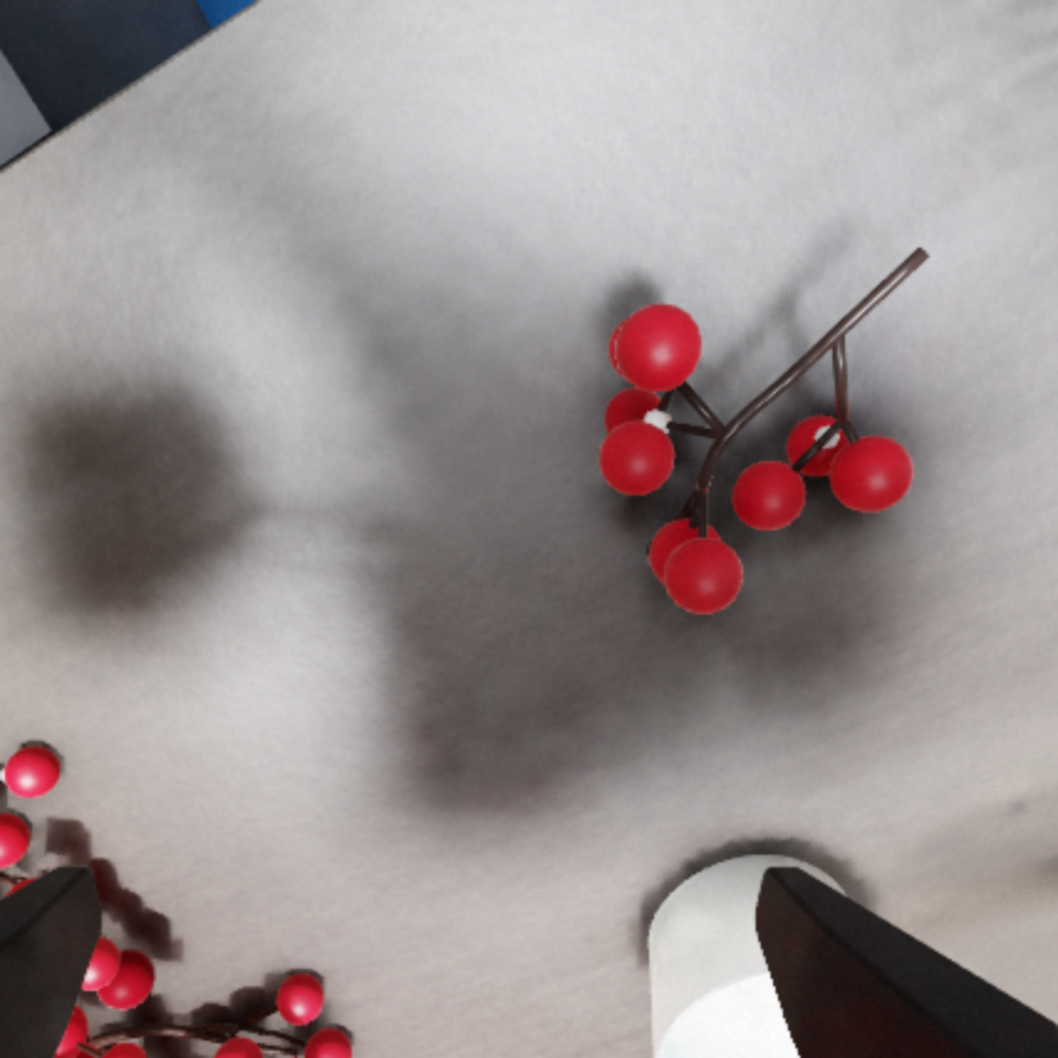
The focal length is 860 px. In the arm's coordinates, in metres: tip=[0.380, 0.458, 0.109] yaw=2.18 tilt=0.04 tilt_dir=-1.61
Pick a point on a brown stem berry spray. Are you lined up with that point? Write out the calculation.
Brown stem berry spray: pixel (878, 474)
Where the gripper would land: (445, 601)
Gap right in the image ≈ 0.074 m
Gap up in the image ≈ 0.038 m
Image right, in the arm's axes = (cos(yaw), sin(yaw)) = (cos(2.18), sin(2.18)) = (-0.572, 0.820)
Image up, in the arm's axes = (-sin(yaw), cos(yaw)) = (-0.820, -0.572)
Move = gap right × image right + gap up × image up = 0.074 × (-0.572, 0.820) + 0.038 × (-0.820, -0.572) = (-0.073, 0.039) m
Goal = tip + move = (0.380, 0.458) + (-0.073, 0.039) = (0.307, 0.497) m
Length of the move = √((-0.073)² + 0.039²) = 0.083 m
Lined up (within 0.02 m)? 0.083 ≥ 0.02, so no
